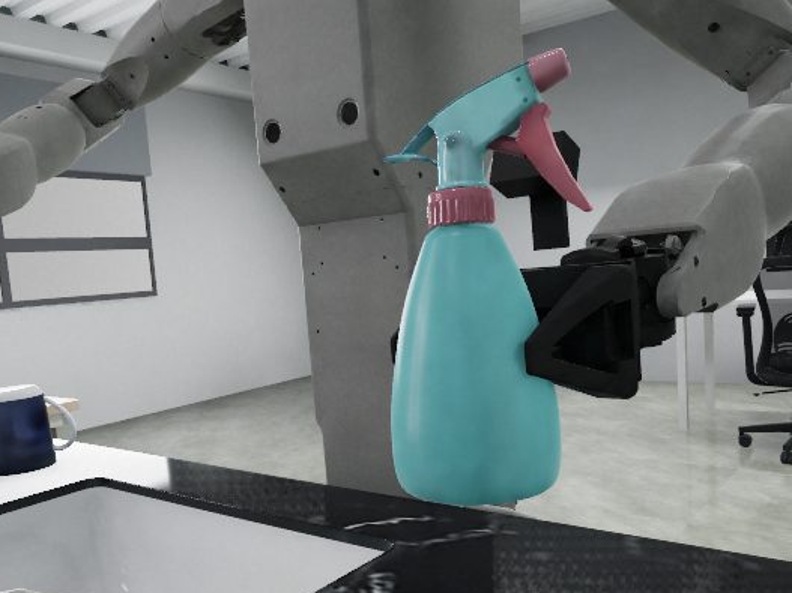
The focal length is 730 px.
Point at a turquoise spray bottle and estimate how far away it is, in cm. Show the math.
Pixel: (477, 440)
Endpoints: (460, 223), (481, 505)
Apparent size = sqrt((481 - 460)^2 + (505 - 223)^2) = 283 px
Real size ≈ 12.7 cm
Depth = focal length * real size / apparent size = 730 * 12.7 / 283 = 32.8 cm
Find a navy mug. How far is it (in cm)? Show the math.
Pixel: (17, 412)
Endpoints: (18, 385), (33, 471)
Apparent size = sqrt((33 - 18)^2 + (471 - 385)^2) = 87 px
Real size ≈ 10.1 cm
Depth = focal length * real size / apparent size = 730 * 10.1 / 87 = 84.7 cm
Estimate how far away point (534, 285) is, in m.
0.40
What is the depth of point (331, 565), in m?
0.60
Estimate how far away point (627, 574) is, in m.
0.46
